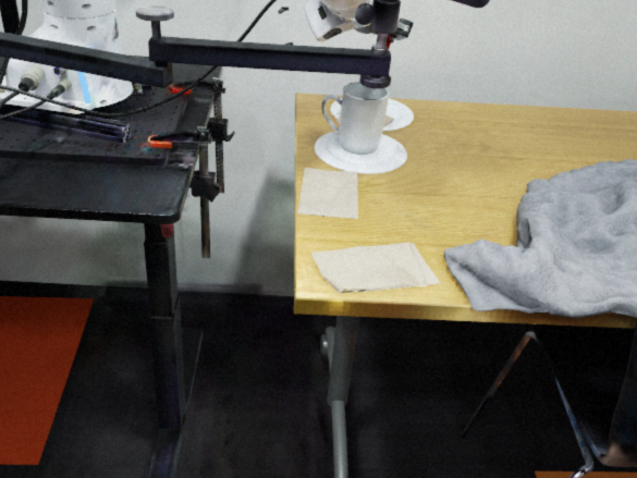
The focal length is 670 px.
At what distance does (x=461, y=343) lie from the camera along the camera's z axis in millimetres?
2066

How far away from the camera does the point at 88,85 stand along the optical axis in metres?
1.063

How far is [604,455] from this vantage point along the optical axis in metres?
1.169

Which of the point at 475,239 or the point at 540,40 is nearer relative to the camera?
the point at 475,239

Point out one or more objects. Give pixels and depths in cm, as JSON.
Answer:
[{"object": "white mug", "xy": [356, 129], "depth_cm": 130.0}, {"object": "gray cloth", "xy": [627, 234], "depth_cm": 113.4}, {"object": "white round plate", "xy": [389, 161], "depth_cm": 133.9}]

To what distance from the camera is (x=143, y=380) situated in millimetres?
1841

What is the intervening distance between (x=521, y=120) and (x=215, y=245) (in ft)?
3.204

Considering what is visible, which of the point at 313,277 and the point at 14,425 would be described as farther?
the point at 14,425

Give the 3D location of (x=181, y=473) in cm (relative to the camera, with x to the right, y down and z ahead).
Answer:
(-33.2, 56.6, 161.6)

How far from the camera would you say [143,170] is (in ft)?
3.385

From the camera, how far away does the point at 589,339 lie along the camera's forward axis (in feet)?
4.752

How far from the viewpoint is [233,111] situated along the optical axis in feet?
5.908

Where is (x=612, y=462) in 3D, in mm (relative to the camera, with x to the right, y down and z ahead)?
(490, 372, 1137)

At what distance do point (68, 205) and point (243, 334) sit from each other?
1137 mm

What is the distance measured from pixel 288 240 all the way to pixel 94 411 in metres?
0.734

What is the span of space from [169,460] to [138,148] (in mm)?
820

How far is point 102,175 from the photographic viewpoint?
1.010m

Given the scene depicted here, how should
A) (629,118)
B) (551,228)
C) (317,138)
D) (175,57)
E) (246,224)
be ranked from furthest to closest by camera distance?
(246,224) → (629,118) → (317,138) → (551,228) → (175,57)
